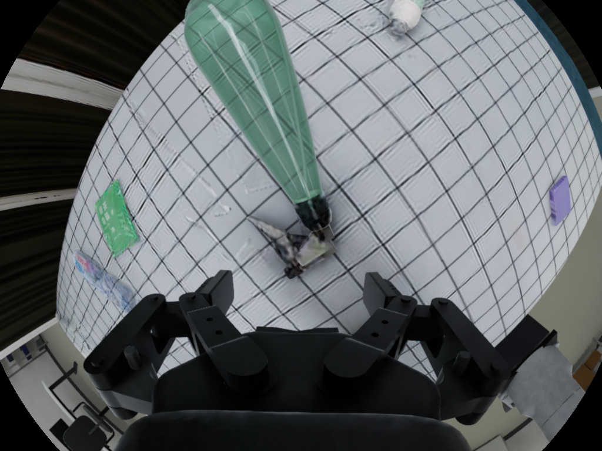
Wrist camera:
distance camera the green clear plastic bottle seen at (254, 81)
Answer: 5.9 inches.
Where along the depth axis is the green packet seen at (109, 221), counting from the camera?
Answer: 10.5 inches.
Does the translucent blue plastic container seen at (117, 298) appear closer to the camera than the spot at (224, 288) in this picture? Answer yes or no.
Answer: No.
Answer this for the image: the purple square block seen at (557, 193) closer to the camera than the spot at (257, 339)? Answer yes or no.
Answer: No.
